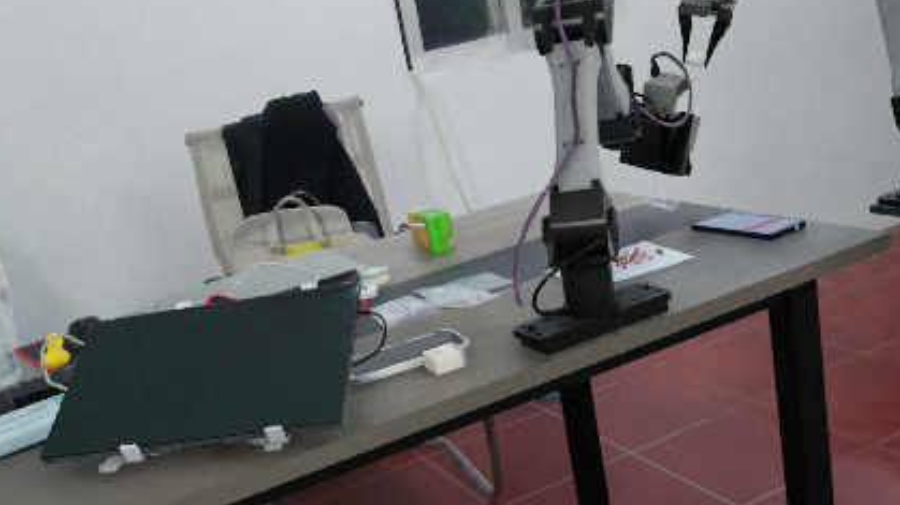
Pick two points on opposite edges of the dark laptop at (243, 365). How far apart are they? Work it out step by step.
True size ≈ 35.7 cm
Endpoints: (66, 388), (354, 352)
Size in the image = sqrt((354 - 66)^2 + (388 - 352)^2) = 290 px
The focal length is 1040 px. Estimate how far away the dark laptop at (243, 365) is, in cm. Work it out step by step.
Distance from the camera = focal length * true size / size in the image = 1040 * 35.7 / 290 = 128.0 cm
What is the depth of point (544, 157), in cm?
326.7
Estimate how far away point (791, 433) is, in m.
1.538
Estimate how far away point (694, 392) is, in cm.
289.6
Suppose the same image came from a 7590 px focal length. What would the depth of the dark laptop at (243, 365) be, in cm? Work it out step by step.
Distance from the camera = focal length * true size / size in the image = 7590 * 35.7 / 290 = 934.4 cm
